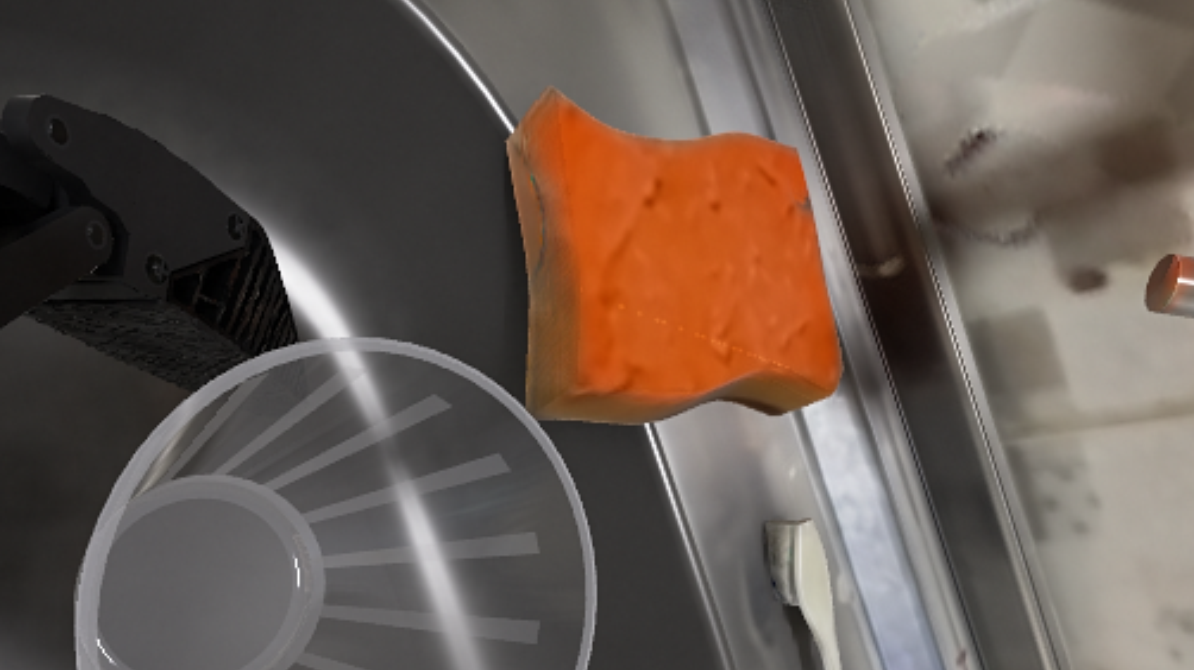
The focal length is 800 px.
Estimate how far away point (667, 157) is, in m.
0.201
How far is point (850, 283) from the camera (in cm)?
26.6
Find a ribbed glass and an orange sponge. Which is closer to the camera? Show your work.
Ribbed glass: pixel (327, 607), depth ≈ 24.2 cm
Orange sponge: pixel (655, 310), depth ≈ 19.3 cm
Comparison: 19.3 < 24.2
Closer to the camera: orange sponge
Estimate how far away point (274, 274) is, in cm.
16.0
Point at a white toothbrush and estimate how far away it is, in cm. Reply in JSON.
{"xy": [795, 561], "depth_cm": 22.4}
